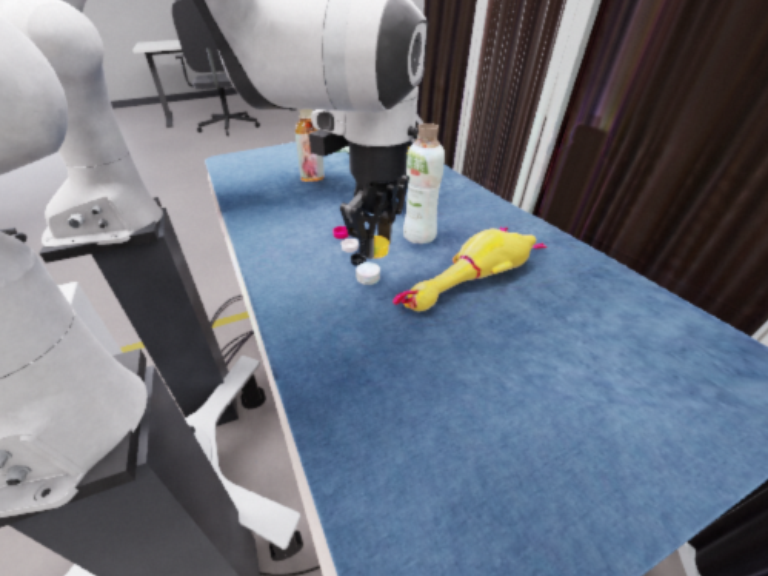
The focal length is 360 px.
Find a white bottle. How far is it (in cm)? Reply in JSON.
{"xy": [427, 144], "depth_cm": 60.1}
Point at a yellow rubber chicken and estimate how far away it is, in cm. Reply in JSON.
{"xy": [487, 253], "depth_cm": 58.3}
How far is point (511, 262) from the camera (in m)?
0.597
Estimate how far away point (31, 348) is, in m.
0.301
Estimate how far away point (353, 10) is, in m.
0.278
